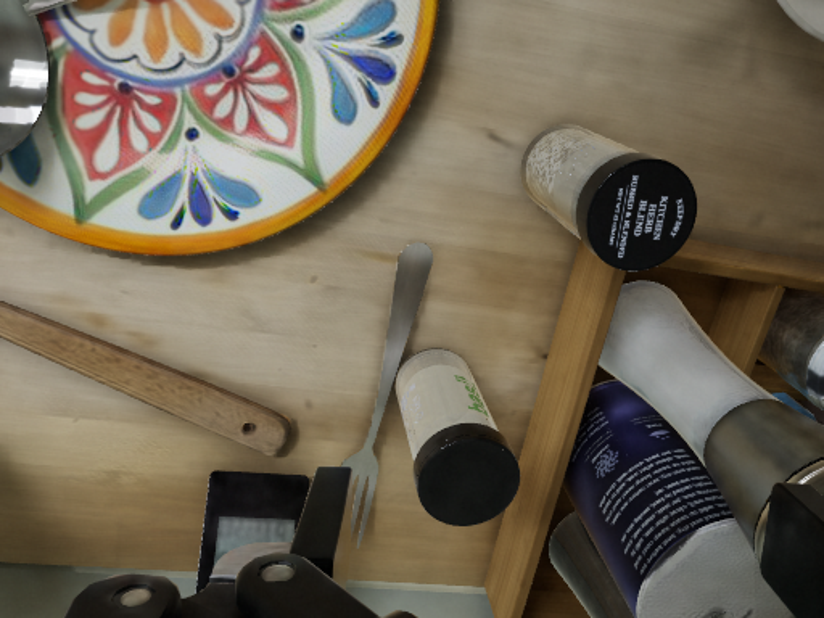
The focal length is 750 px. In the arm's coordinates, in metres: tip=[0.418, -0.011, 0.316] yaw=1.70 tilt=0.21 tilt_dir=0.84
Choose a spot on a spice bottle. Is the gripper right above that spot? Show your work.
Spice bottle: pixel (446, 379)
Spot straight below the gripper: (398, 202)
Error right in the image ≈ 0.024 m
Error up in the image ≈ -0.087 m
Image right, in the arm's axes = (cos(yaw), sin(yaw)) = (cos(1.70), sin(1.70)) = (-0.129, 0.992)
Image up, in the arm's axes = (-sin(yaw), cos(yaw)) = (-0.992, -0.129)
Move = error right × image right + error up × image up = 0.024 × (-0.129, 0.992) + (-0.087) × (-0.992, -0.129) = (0.083, 0.035) m
Target = tip + move = (0.418, -0.011) + (0.083, 0.035) = (0.501, 0.024) m
Distance to move = √(0.083² + 0.035²) = 0.090 m
Lined up (within 0.02 m)? 0.090 ≥ 0.02, so no
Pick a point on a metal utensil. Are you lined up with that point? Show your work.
Metal utensil: pixel (417, 251)
Spot straight below the gripper: (398, 202)
Error right in the image ≈ 0.012 m
Error up in the image ≈ -0.027 m
Image right, in the arm's axes = (cos(yaw), sin(yaw)) = (cos(1.70), sin(1.70)) = (-0.129, 0.992)
Image up, in the arm's axes = (-sin(yaw), cos(yaw)) = (-0.992, -0.129)
Move = error right × image right + error up × image up = 0.012 × (-0.129, 0.992) + (-0.027) × (-0.992, -0.129) = (0.025, 0.015) m
Target = tip + move = (0.418, -0.011) + (0.025, 0.015) = (0.443, 0.004) m
Distance to move = √(0.025² + 0.015²) = 0.029 m
Lined up (within 0.02 m)? 0.029 ≥ 0.02, so no
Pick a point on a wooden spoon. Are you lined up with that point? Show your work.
Wooden spoon: pixel (211, 409)
Spot straight below the gripper: (398, 202)
Error right in the image ≈ -0.105 m
Error up in the image ≈ -0.118 m
Image right, in the arm's axes = (cos(yaw), sin(yaw)) = (cos(1.70), sin(1.70)) = (-0.129, 0.992)
Image up, in the arm's axes = (-sin(yaw), cos(yaw)) = (-0.992, -0.129)
Move = error right × image right + error up × image up = -0.105 × (-0.129, 0.992) + (-0.118) × (-0.992, -0.129) = (0.131, -0.089) m
Target = tip + move = (0.418, -0.011) + (0.131, -0.089) = (0.549, -0.100) m
Distance to move = √(0.131² + (-0.089)²) = 0.158 m
Lined up (within 0.02 m)? 0.158 ≥ 0.02, so no
